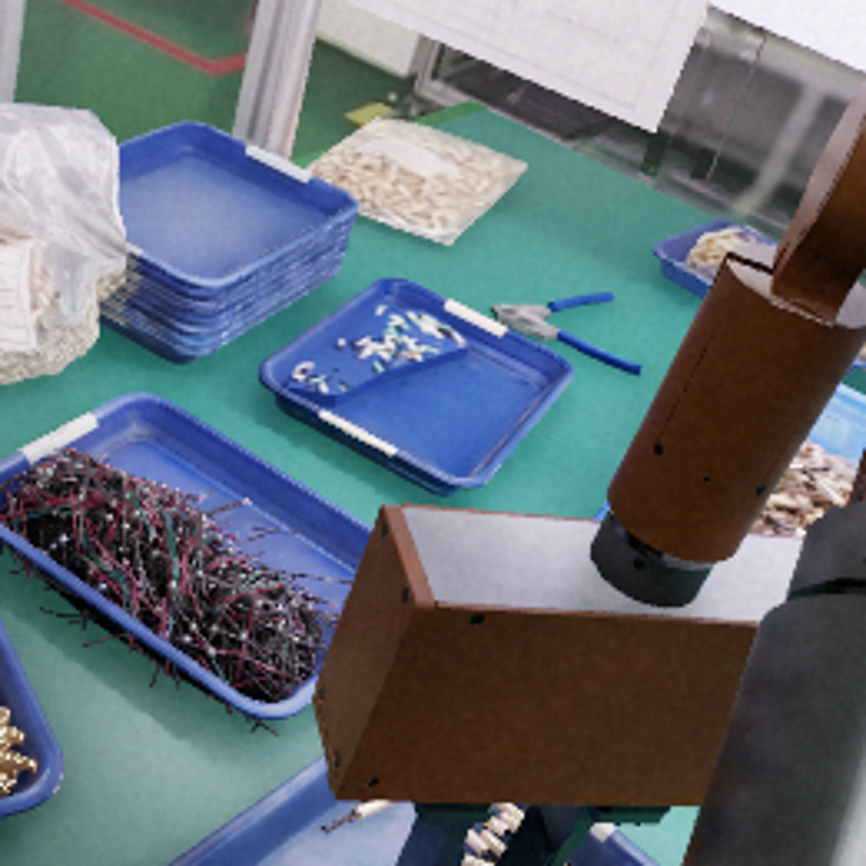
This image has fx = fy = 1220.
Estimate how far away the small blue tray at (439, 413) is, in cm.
85.7
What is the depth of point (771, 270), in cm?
31.0
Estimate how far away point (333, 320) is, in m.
0.87
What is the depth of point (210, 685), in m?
0.57
